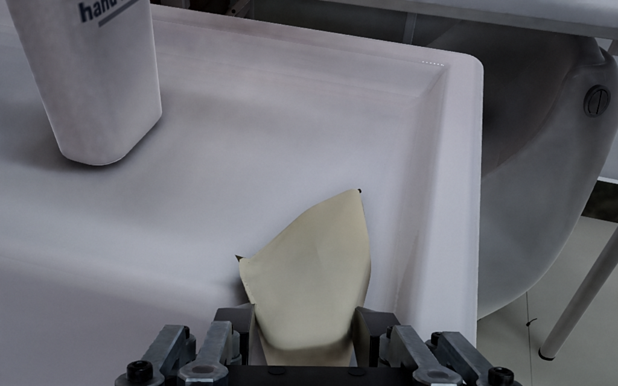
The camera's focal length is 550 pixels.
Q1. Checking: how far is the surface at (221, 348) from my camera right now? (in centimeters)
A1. approximately 13.4 cm

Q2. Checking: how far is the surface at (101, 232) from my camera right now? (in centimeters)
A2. approximately 27.0 cm

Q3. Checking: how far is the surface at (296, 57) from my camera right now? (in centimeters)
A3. approximately 38.5 cm

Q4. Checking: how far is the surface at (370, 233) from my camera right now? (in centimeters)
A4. approximately 27.9 cm

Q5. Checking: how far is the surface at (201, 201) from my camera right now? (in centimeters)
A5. approximately 29.0 cm

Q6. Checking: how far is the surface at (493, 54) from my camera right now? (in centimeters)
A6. approximately 99.4 cm

